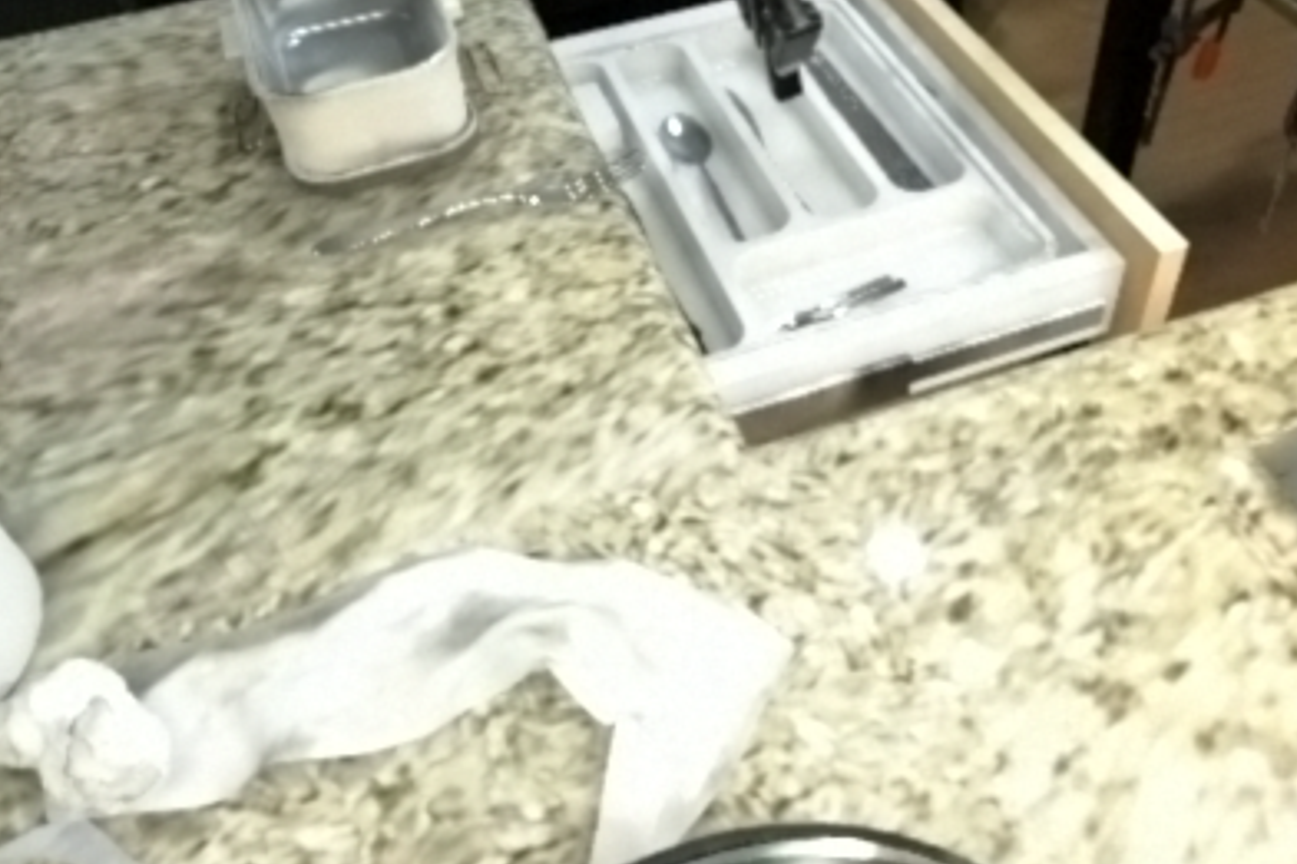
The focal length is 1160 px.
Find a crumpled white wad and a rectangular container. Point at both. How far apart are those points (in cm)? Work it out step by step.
Crumpled white wad: pixel (67, 720), depth ≈ 43.5 cm
Rectangular container: pixel (325, 38), depth ≈ 79.7 cm
Offset in the image plane ≈ 36.6 cm
Depth offset = 79.7 - 43.5 = 36.2 cm
Distance = √(offset in the image plane² + depth offset²) = √(36.6² + 36.2²) = 51.5 cm
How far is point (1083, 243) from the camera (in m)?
0.744
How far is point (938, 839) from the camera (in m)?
0.422
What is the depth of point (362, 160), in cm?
68.8
